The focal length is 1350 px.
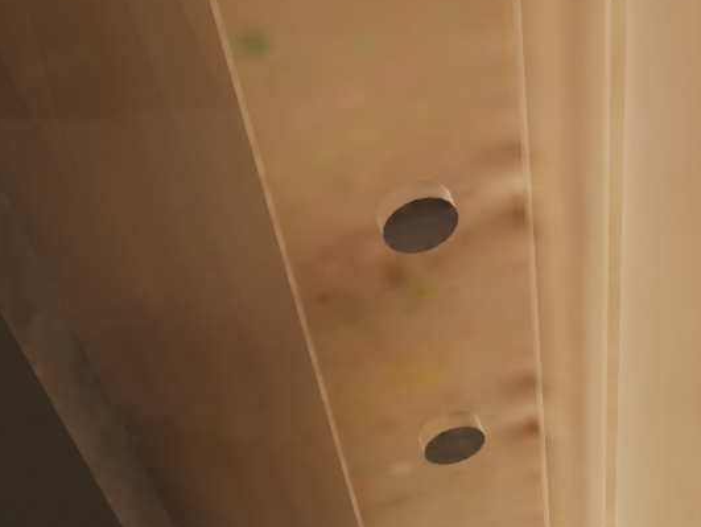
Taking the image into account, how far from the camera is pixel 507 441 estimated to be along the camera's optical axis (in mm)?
280

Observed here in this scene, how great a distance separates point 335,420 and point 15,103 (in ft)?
0.354

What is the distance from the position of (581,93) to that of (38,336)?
0.086 meters

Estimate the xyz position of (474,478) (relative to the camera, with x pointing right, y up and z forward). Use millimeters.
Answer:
(27, -46, 288)

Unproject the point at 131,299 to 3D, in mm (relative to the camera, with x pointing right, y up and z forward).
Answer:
(-33, -6, 206)

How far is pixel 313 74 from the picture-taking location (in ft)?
0.647

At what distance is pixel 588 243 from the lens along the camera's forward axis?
22.6cm

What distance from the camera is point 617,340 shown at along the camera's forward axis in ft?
0.778

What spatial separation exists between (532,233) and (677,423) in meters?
0.041

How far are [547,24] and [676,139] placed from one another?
30 millimetres

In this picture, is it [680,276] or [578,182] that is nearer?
[680,276]

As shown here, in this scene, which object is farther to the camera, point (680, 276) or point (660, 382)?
point (660, 382)

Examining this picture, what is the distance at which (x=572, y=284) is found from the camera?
0.778ft

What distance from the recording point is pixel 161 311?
0.209 m

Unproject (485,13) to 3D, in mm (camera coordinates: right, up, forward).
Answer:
(19, 36, 197)

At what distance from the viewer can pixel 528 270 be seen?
0.240 meters

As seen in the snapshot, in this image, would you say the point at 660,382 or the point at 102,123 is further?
the point at 660,382

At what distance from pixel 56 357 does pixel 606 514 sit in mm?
142

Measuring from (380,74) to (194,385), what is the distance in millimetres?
62

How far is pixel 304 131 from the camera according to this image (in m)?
0.204

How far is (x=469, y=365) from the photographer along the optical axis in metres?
0.258
